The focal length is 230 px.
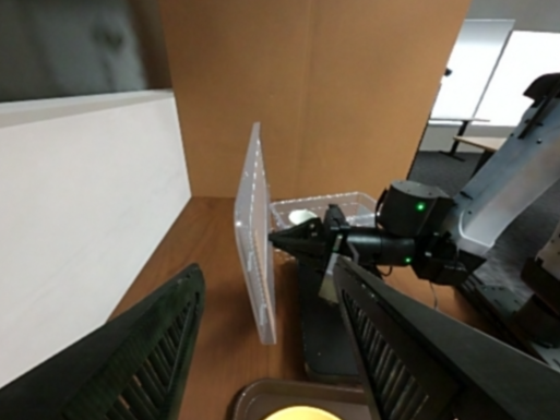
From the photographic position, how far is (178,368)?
0.073m

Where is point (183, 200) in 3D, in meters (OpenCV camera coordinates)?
(-0.344, -0.034, 0.795)

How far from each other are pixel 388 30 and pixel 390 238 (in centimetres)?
62.0

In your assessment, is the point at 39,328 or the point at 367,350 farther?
the point at 39,328

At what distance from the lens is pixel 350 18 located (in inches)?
23.86

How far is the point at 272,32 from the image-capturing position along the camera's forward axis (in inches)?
24.25

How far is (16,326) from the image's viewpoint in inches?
10.27

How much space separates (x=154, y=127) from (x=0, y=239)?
414 millimetres

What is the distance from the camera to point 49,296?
0.301 m

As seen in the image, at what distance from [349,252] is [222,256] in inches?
15.20

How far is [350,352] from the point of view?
0.391m

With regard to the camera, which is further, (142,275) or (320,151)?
(320,151)

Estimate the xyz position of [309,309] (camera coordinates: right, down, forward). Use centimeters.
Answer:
(5.9, 20.2, 46.1)

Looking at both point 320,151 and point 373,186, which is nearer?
point 320,151

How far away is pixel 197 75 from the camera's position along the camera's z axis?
0.663 metres

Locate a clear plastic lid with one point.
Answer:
(255, 266)

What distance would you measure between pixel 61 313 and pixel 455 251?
55.0 cm

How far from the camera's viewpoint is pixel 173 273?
0.525 m
